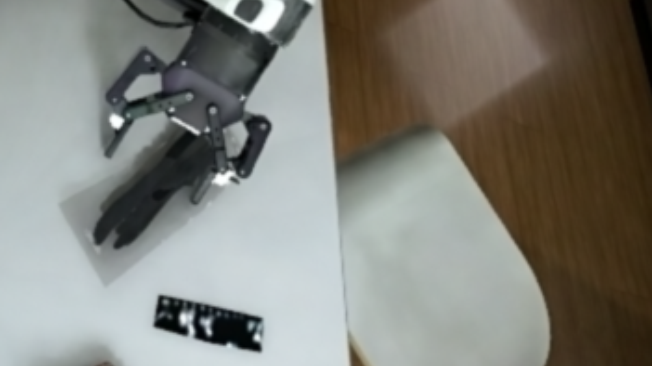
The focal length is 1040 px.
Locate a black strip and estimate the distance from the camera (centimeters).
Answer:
(244,337), 95.8 centimeters

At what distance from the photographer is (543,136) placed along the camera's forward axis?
2.615 m

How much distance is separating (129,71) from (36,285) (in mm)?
204

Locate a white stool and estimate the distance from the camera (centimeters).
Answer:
(420, 261), 138.9 centimeters

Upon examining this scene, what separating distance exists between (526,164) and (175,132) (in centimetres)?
164.4

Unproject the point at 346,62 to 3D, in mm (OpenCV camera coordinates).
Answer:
(46, -271, 2329)

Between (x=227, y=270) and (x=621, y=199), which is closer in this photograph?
(x=227, y=270)

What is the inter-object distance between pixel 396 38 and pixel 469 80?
0.726 ft

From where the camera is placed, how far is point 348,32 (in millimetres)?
2378

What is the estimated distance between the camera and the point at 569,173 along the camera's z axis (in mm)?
2606

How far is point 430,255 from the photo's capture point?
4.605 feet

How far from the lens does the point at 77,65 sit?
0.991 meters

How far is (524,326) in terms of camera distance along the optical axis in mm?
1442

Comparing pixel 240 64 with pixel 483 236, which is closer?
pixel 240 64

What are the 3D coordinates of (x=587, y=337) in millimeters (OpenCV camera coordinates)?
(592, 348, 2367)

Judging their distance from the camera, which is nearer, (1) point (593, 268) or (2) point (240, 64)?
(2) point (240, 64)

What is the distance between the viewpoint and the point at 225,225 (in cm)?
100.5

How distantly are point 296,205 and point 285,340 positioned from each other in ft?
0.493

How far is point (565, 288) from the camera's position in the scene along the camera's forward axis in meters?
2.399
